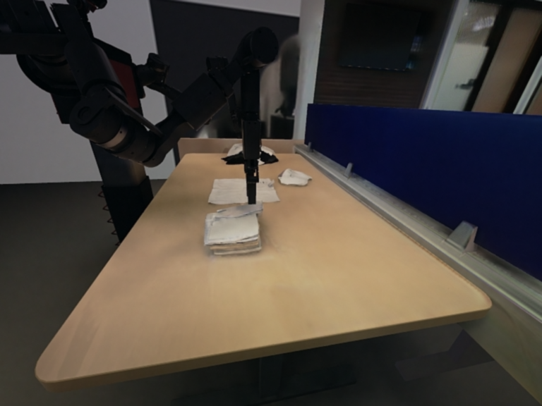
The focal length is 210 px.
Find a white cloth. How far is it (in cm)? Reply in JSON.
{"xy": [234, 211], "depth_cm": 68.3}
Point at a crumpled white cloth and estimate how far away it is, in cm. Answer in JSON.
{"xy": [293, 175], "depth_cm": 115.2}
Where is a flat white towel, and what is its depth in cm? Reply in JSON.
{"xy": [218, 197], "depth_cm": 93.6}
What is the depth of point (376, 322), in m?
0.426
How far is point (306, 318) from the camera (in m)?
0.428
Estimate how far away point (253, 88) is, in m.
0.497
